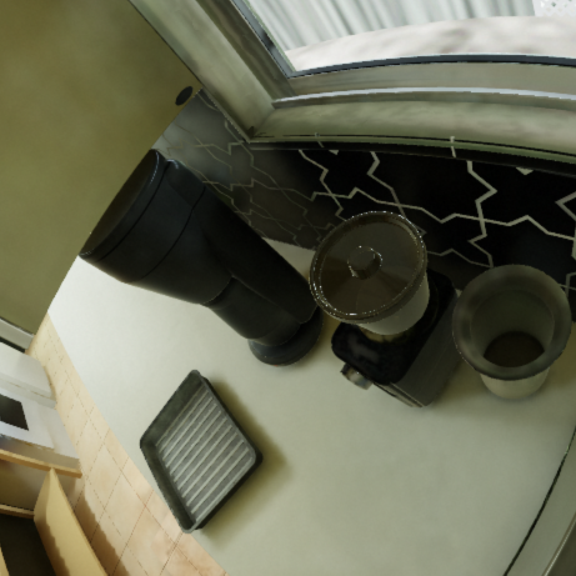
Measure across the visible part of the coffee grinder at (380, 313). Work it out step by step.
Real span ~ 15.5 cm
Opposite edges: (335, 330), (454, 288)
Apparent span = sqrt((454 - 335)**2 + (330 - 288)**2) = 126 px
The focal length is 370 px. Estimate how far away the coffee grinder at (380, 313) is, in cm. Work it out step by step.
Depth = focal length * real span / apparent span = 370 * 15.5 / 126 = 45.5 cm
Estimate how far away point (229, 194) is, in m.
0.719
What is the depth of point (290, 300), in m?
0.609
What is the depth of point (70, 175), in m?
0.304
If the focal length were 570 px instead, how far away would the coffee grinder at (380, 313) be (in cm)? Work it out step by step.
Depth = focal length * real span / apparent span = 570 * 15.5 / 126 = 70.1 cm
